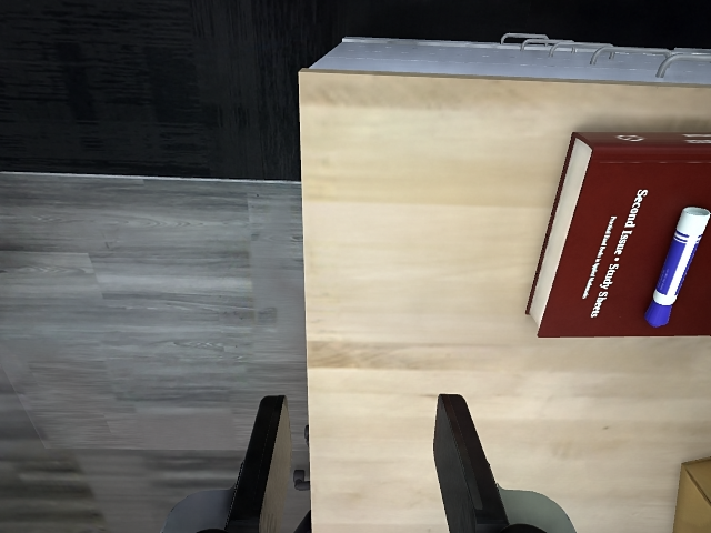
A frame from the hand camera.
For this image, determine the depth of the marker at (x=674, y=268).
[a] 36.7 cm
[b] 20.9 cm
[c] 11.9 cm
a
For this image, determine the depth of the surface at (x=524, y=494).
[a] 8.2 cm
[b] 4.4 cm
a
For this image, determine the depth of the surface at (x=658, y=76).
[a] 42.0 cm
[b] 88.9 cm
a
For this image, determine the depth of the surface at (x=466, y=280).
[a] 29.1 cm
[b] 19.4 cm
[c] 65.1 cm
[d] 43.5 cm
d
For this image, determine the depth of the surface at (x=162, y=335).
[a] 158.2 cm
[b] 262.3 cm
a
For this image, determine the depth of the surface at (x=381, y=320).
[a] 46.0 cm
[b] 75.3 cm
a
